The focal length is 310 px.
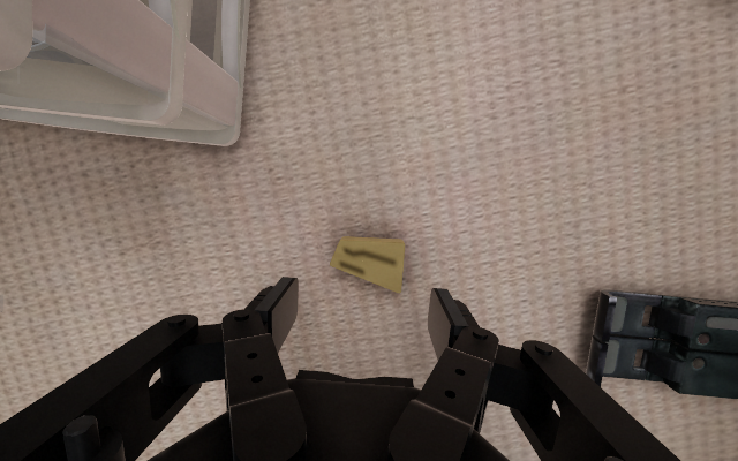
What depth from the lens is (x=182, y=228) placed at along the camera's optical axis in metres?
0.210

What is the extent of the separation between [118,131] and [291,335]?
174 mm

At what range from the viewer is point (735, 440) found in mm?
218

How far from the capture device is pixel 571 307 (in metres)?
0.211

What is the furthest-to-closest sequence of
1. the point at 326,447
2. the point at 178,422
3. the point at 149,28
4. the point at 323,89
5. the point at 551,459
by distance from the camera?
1. the point at 178,422
2. the point at 323,89
3. the point at 149,28
4. the point at 551,459
5. the point at 326,447

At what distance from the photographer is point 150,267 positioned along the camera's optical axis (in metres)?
0.214

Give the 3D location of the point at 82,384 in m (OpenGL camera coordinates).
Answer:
(-0.066, -0.036, -0.071)

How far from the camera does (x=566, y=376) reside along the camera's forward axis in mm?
86

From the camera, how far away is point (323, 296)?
21.3cm

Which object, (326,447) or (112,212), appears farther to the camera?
(112,212)

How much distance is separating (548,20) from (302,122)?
0.542ft

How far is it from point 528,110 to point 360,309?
171mm

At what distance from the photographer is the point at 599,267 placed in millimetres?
207

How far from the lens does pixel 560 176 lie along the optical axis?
0.200m

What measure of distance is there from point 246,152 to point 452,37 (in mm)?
151

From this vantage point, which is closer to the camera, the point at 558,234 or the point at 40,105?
the point at 40,105

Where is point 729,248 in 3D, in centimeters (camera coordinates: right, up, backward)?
(24.0, -1.2, -20.4)
